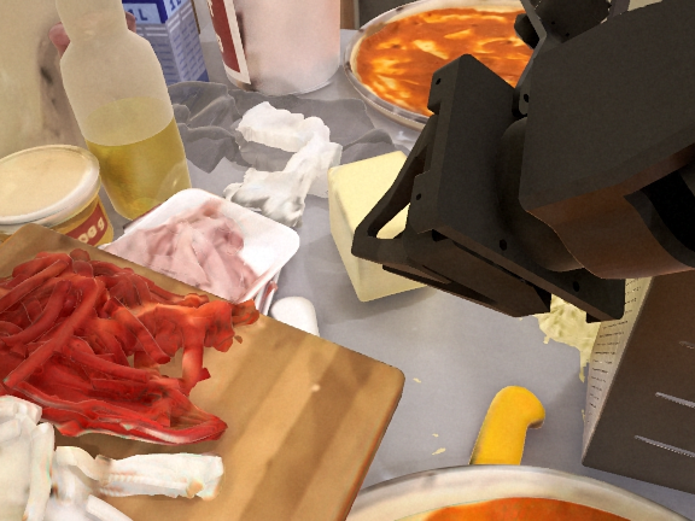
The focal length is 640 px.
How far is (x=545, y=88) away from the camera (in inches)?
7.73

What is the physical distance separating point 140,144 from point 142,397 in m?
0.323

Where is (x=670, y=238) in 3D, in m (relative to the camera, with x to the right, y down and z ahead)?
(0.089, -0.006, 0.178)

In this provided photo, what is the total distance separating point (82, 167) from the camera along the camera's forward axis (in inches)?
22.33

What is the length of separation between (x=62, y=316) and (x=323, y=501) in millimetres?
161

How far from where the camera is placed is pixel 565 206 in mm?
181

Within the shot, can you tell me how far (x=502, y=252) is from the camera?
21.1 centimetres

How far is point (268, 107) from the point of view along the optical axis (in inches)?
26.22

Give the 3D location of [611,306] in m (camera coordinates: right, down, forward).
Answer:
(0.099, 0.017, 0.243)

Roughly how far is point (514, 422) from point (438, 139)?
0.899ft

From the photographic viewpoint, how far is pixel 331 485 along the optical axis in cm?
28.6

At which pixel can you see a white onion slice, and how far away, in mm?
[45,454], 253 mm

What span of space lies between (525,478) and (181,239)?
31.7 centimetres

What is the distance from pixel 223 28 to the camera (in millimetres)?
745

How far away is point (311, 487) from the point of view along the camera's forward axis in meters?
0.285

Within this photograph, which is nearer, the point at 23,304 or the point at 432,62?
the point at 23,304

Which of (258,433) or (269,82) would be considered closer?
(258,433)

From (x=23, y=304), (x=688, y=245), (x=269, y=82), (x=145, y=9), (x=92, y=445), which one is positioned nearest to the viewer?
(x=688, y=245)
